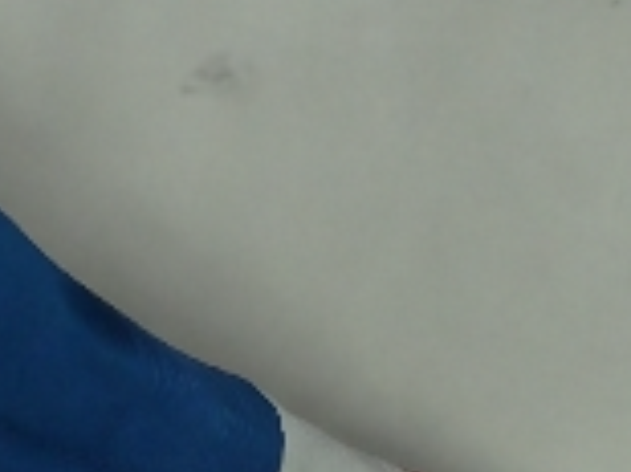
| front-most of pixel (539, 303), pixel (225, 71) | pixel (225, 71) |
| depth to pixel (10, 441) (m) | 0.30 |
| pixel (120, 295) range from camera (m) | 0.36 |
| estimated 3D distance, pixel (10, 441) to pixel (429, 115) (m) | 0.13 |
